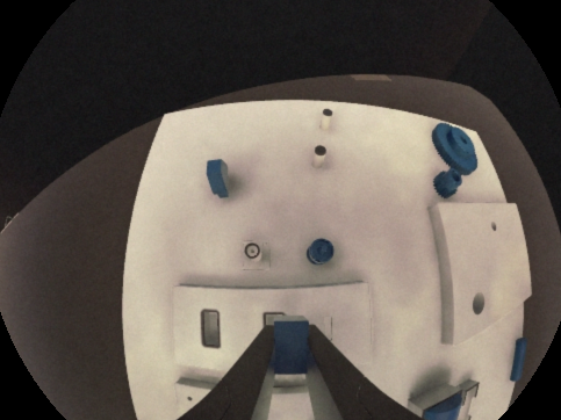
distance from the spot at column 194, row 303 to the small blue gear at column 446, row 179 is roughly 199 millimetres
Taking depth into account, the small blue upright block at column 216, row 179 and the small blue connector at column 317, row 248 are 71 millimetres apart.
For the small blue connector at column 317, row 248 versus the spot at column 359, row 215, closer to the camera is the small blue connector at column 317, row 248.
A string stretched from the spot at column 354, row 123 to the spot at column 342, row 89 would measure 62 millimetres.
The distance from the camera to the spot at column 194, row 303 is 102 millimetres.
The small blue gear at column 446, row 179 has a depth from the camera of 125 millimetres.
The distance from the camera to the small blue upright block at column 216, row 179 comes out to 117 millimetres.
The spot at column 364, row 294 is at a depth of 104 millimetres.
